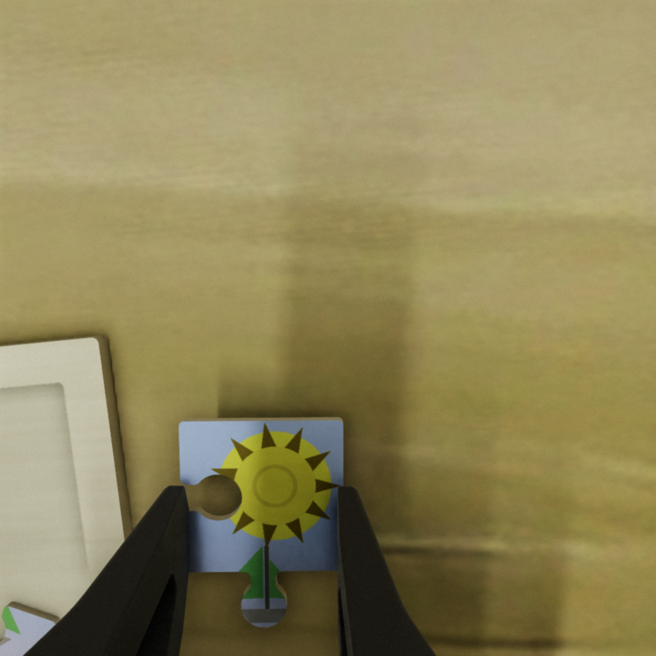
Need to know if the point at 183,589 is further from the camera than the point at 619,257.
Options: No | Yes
No

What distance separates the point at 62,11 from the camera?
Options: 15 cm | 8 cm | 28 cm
15 cm

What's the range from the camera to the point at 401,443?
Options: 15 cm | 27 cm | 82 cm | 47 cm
15 cm

